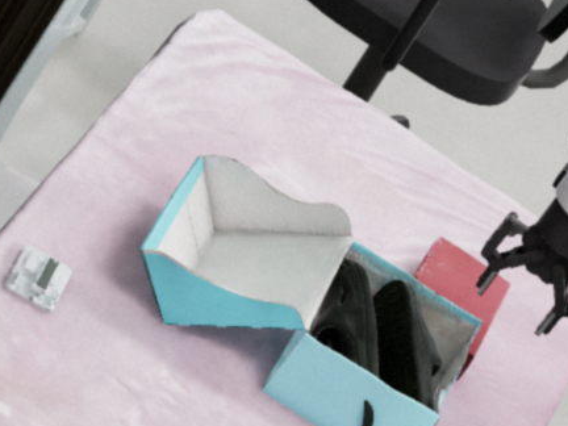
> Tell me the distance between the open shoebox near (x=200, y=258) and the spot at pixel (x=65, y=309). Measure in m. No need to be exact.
0.3 m
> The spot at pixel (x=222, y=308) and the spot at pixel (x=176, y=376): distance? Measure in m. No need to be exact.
0.1 m
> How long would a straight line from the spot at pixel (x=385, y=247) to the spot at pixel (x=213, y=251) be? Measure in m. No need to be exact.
0.3 m
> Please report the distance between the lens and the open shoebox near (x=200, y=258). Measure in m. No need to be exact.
4.6 m
